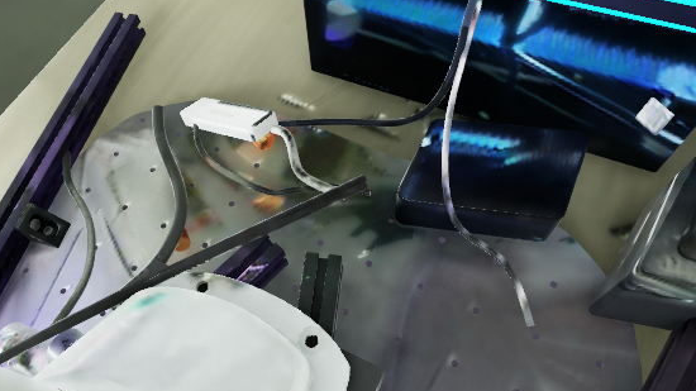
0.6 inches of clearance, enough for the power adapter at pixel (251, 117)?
no
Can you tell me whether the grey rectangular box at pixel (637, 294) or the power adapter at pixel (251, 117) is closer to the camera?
the grey rectangular box
